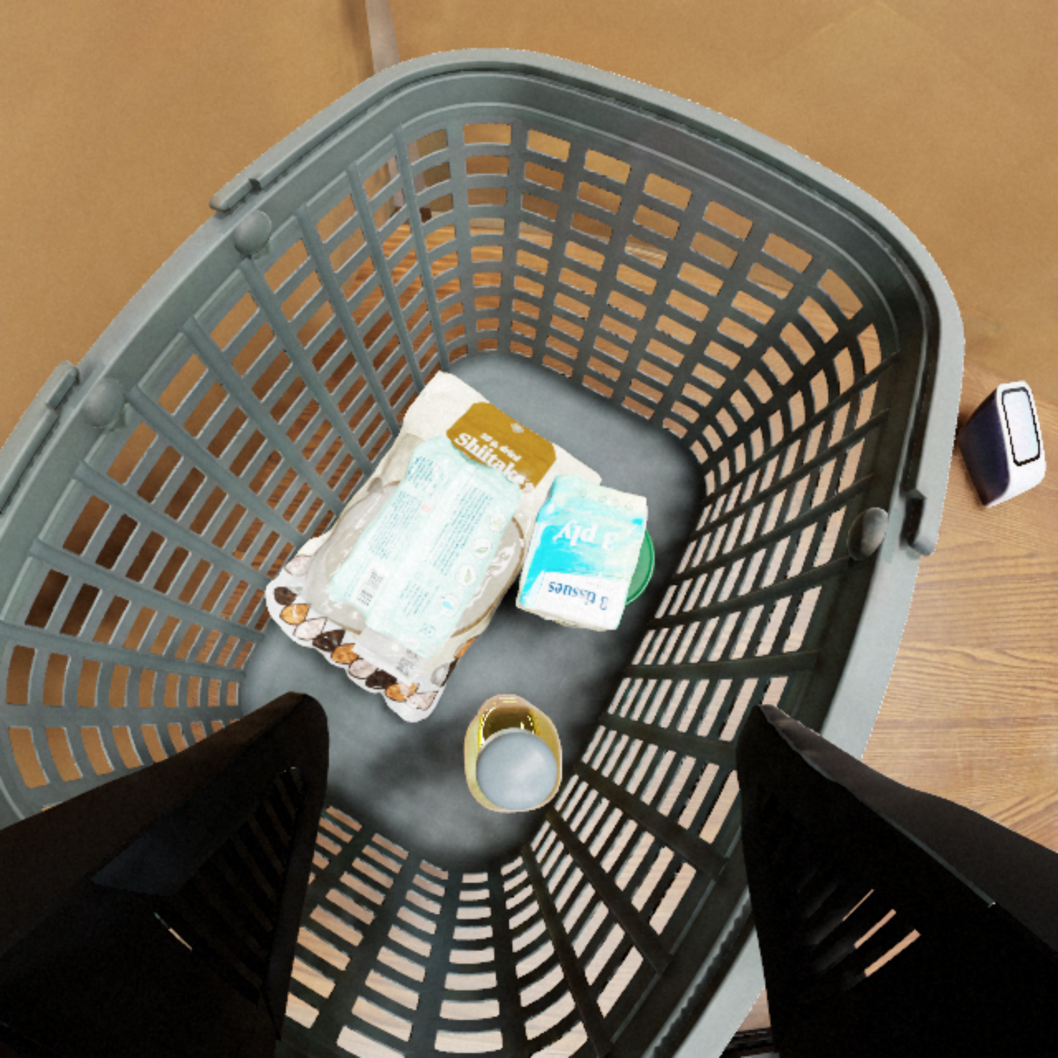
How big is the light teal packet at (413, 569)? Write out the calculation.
Real size: about 12.5 cm
Edge pixels: (375, 629), (482, 464)
Size in the image = sqrt((482 - 375)^2 + (629 - 464)^2) = 197 px
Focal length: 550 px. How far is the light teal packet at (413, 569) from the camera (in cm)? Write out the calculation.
Distance from the camera = focal length * real size / size in the image = 550 * 12.5 / 197 = 34.9 cm
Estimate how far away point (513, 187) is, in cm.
28.3
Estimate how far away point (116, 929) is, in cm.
3.3
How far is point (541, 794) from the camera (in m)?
0.20
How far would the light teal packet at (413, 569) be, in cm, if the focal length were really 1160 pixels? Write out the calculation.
Distance from the camera = focal length * real size / size in the image = 1160 * 12.5 / 197 = 73.6 cm
